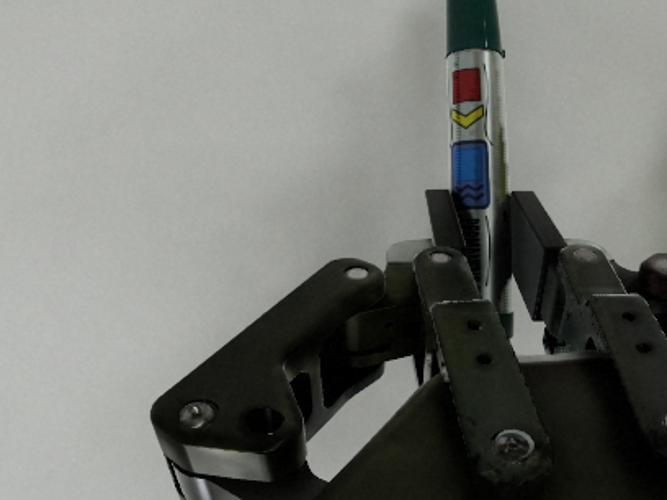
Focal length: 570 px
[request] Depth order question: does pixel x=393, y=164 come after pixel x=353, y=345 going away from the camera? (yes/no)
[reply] yes
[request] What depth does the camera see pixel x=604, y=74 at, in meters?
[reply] 0.204 metres
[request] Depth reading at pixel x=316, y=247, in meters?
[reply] 0.218 metres
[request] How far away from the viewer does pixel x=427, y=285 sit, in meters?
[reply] 0.112 metres
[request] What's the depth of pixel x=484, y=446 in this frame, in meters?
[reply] 0.070 metres
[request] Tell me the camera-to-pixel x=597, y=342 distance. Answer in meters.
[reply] 0.092 metres
